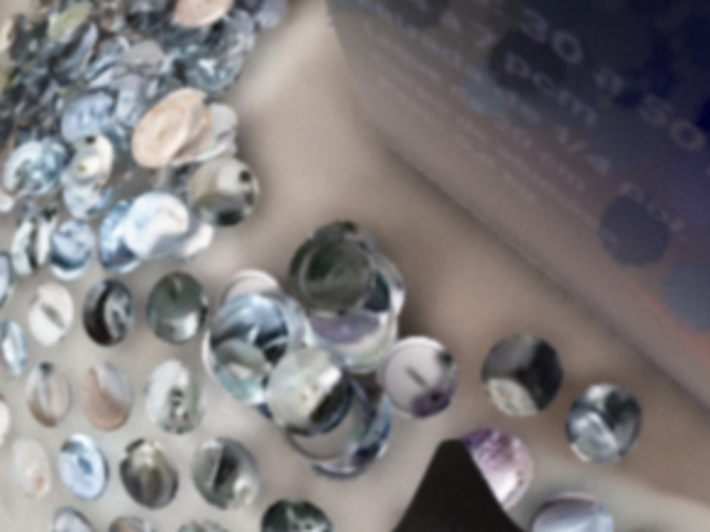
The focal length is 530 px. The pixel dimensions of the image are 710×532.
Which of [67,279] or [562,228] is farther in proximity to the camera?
[67,279]

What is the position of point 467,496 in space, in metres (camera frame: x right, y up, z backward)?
(0.016, -0.035, -0.075)

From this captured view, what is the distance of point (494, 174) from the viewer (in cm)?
10.2

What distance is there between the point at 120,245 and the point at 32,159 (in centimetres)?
4.7

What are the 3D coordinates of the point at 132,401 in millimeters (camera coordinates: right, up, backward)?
(-66, -40, -145)

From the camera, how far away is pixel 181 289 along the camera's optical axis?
0.487ft

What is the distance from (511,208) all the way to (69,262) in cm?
13.6

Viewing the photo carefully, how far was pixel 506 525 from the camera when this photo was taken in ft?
0.21

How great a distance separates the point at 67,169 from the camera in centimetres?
15.2

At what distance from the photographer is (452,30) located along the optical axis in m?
0.07

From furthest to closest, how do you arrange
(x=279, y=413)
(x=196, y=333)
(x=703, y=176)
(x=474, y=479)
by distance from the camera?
1. (x=196, y=333)
2. (x=279, y=413)
3. (x=474, y=479)
4. (x=703, y=176)

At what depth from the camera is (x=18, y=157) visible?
0.16 m

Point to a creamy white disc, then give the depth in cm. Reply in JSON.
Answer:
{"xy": [32, 467], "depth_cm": 14.8}

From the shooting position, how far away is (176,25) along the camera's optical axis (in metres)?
0.15

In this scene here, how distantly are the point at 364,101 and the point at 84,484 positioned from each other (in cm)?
14.0

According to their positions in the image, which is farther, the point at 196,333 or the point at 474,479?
the point at 196,333

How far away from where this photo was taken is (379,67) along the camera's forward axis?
0.10 m

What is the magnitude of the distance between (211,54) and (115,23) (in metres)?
0.05
